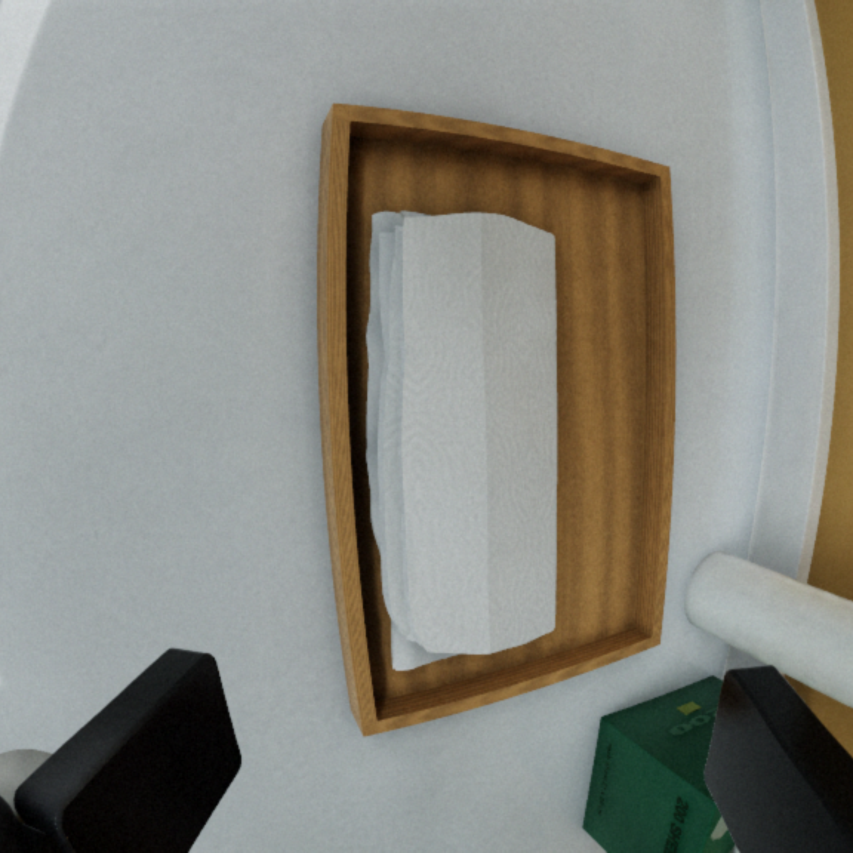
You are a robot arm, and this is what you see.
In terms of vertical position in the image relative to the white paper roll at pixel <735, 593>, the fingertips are further down.
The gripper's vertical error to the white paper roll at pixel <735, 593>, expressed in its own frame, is 3.9 inches down.
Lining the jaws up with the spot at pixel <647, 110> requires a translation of 3.9 inches right and 8.3 inches up.
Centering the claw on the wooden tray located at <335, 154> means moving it 2.5 inches left and 5.3 inches up.
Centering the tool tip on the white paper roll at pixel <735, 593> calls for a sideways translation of 6.2 inches right.
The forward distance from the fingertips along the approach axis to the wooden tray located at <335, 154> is 5.8 inches.
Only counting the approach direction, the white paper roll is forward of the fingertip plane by 9.7 inches.
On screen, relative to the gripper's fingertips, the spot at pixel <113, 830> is lower.
